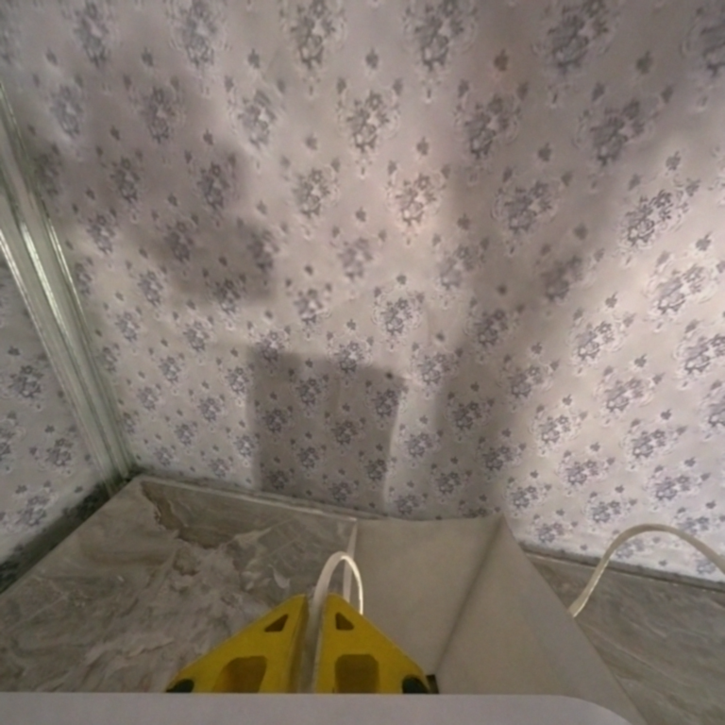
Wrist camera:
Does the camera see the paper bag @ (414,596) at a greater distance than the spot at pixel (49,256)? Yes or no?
no

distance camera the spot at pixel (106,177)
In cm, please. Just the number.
35.3

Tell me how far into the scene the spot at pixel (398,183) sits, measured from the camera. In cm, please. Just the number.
30.5

